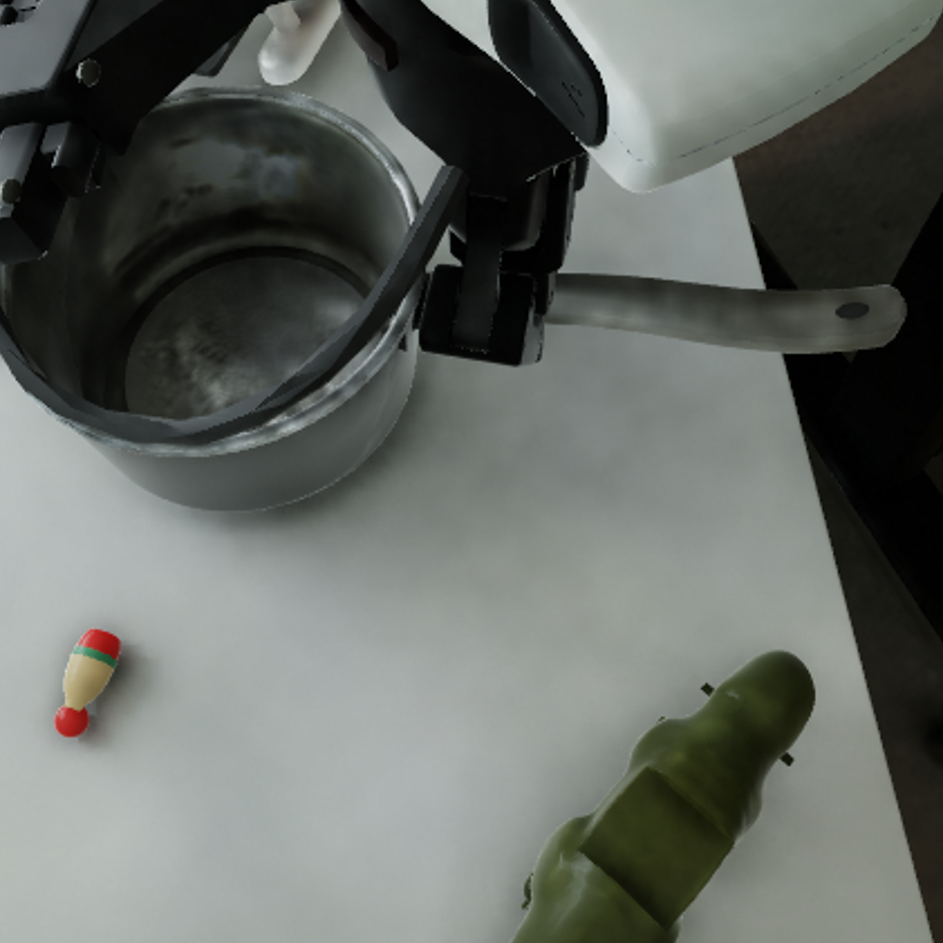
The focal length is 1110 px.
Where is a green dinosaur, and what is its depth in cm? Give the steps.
Pixel: (592, 903)
Opposite edges: (564, 823), (689, 906)
Span in pixels = √((689 − 564)² + (906 − 823)²) = 150 px
Actual span ≈ 4.3 cm
Depth = focal length × actual span ÷ span in pixels = 1110 × 4.3 ÷ 150 = 31.8 cm
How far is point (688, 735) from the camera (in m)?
0.34
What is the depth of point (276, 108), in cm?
41.4
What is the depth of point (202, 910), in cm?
37.3
